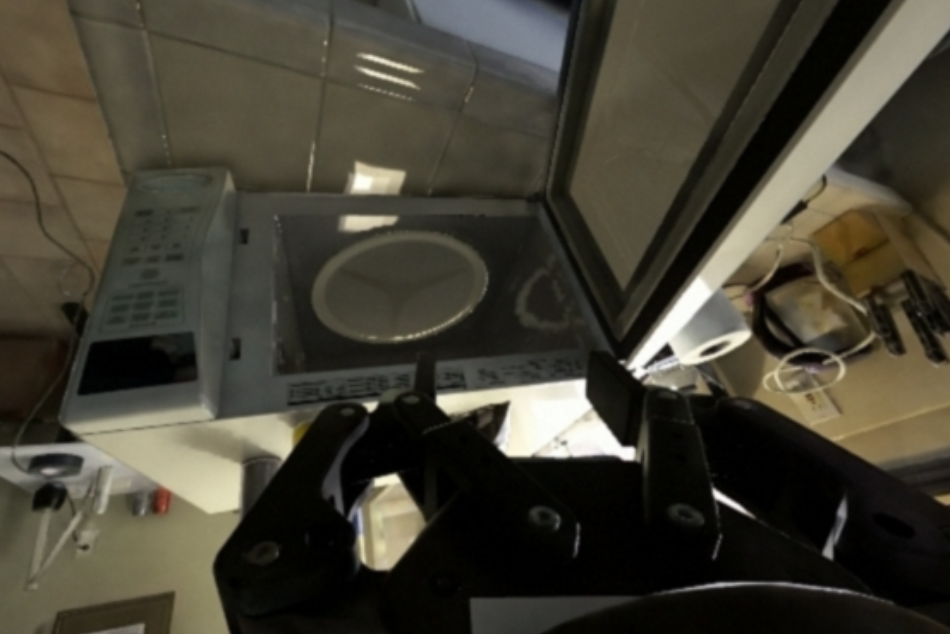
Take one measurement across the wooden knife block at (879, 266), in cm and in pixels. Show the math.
True size ≈ 19.0 cm
Endpoints: (844, 213), (902, 300)
Size in the image = √((902 − 844)² + (300 − 213)²) = 105 px
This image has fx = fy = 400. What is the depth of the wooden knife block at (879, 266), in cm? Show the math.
Distance from the camera = focal length × true size / size in the image = 400 × 19.0 / 105 = 72.4 cm
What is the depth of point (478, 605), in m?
0.062
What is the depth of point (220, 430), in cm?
35.5
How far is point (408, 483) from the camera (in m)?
0.119
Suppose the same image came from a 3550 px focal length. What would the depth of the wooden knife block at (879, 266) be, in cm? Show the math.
Distance from the camera = focal length × true size / size in the image = 3550 × 19.0 / 105 = 642.4 cm
